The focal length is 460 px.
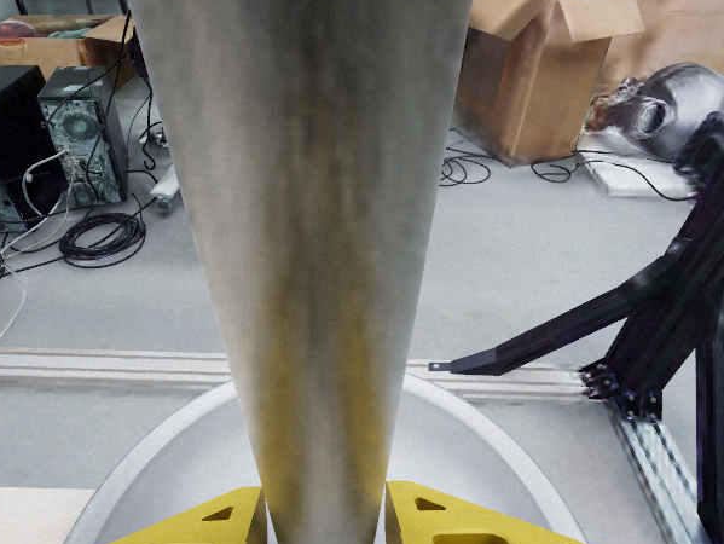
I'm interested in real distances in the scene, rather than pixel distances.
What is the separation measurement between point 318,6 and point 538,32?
1684mm

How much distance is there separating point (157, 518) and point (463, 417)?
99mm

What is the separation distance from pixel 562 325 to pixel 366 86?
0.91m

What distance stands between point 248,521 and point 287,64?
0.07 meters

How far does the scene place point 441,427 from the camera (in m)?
0.15

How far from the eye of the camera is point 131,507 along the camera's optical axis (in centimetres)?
12.6

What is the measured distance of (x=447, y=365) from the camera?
0.94 metres

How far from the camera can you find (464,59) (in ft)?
5.82

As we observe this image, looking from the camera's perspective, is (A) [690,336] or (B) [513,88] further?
(B) [513,88]

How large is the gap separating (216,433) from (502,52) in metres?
1.73

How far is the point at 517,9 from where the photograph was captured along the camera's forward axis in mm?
1426

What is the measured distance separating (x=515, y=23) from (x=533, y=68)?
0.506ft

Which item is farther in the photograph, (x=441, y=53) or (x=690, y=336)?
(x=690, y=336)

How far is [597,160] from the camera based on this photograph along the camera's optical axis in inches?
65.24

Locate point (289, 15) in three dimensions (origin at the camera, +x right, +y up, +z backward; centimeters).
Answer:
(-0.3, 1.0, -1.9)

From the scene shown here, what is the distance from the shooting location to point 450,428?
0.15 metres

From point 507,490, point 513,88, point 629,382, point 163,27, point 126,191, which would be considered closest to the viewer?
point 163,27

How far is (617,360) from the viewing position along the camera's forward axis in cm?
90.2

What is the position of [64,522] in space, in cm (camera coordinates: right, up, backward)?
(-10.2, -8.6, -15.2)

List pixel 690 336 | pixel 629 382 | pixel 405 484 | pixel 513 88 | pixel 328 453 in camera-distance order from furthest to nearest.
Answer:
1. pixel 513 88
2. pixel 629 382
3. pixel 690 336
4. pixel 405 484
5. pixel 328 453

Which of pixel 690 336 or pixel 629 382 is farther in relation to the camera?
pixel 629 382

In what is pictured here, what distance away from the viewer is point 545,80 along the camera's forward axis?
152.6 centimetres

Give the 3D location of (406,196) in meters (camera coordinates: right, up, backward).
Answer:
(0.003, 0.005, -0.028)
